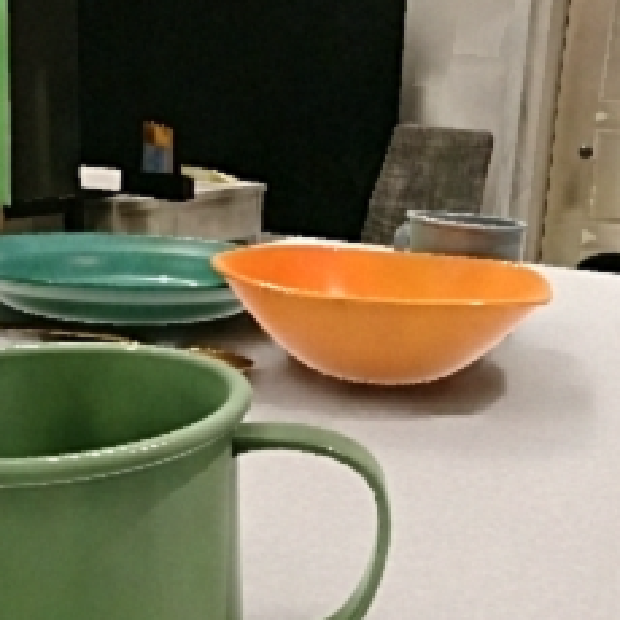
1. Quick one: the green mug at (68, 575) or the teal green plate at (79, 270), which is farther out from the camera? Answer in JSON.
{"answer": "teal green plate"}
2. how far away is the grey mug at (483, 230) from the camera in this shot
Answer in mm. Answer in JSON.
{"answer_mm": 635}
3. Tell me how far it is between the orange bowl at (359, 305) and pixel (362, 513). Answer in mm. Answer in JSON.
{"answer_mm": 143}
4. i need the depth for the orange bowl at (359, 305)
Answer in mm. Answer in JSON.
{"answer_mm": 469}
5. Tell me the distance from the viewpoint to pixel (424, 284). Answer in mm. Answer in JSON.
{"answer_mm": 631}
